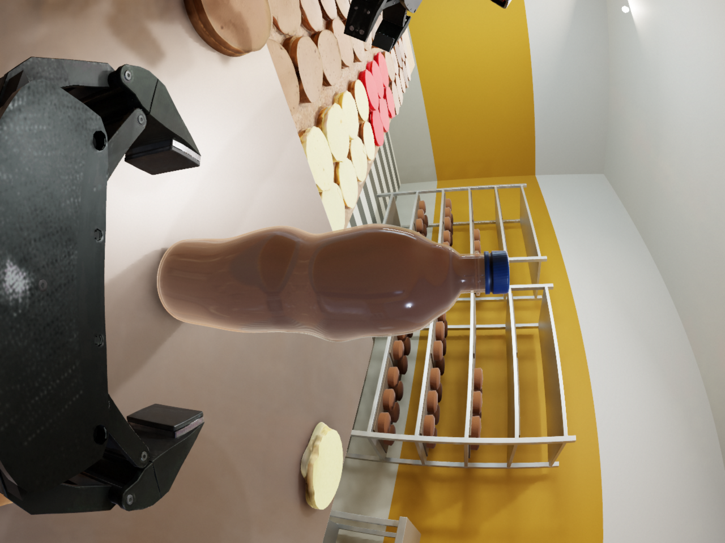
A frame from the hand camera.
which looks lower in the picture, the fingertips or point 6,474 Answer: Point 6,474.
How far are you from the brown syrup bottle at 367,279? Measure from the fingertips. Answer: 10 cm.
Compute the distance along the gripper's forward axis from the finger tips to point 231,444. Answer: 20 cm.
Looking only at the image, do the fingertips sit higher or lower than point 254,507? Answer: Higher.
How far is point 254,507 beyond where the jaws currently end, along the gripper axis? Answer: 23 cm.
